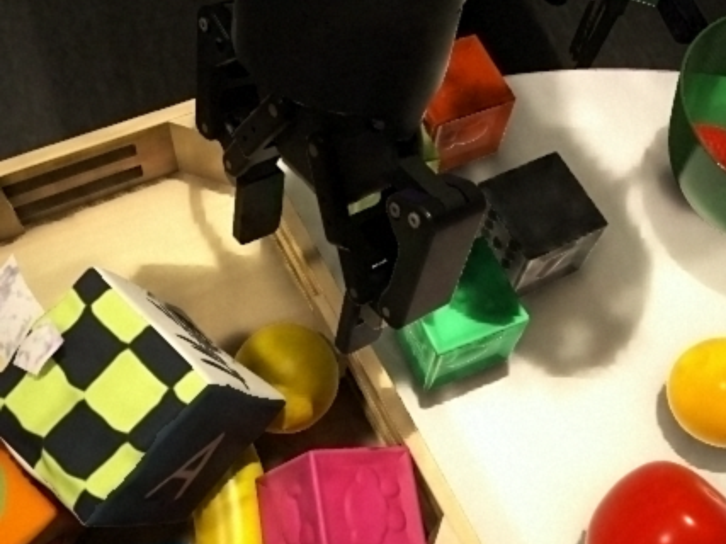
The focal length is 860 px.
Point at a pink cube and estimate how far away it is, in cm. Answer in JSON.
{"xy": [369, 512], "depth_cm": 37.5}
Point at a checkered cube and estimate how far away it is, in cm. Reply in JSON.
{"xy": [104, 356], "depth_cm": 33.5}
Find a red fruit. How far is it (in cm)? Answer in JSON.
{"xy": [645, 524], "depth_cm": 38.7}
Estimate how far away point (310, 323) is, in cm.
47.4
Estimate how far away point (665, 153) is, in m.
0.570
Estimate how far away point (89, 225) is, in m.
0.482
